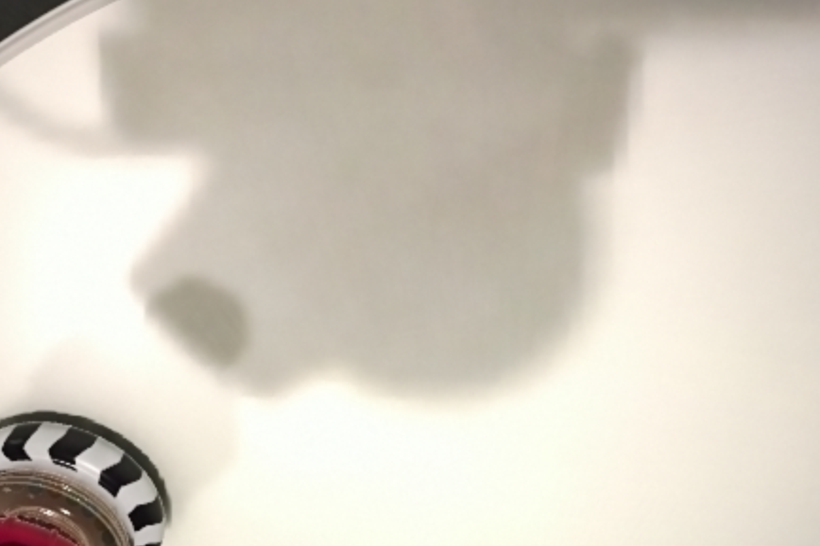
How far left or right should I steer the arm to line up with the point at (586, 155)?
a: right: 4.3 inches b: left: 4.3 inches
-> a
How far left or right should I steer the arm to line up with the point at (354, 187)?
a: left: 0.9 inches b: right: 0.9 inches
-> b
How far must the jaws travel forward to reach the level of the point at (354, 187)?
a: 17.5 inches b: 5.3 inches c: 9.6 inches
-> c
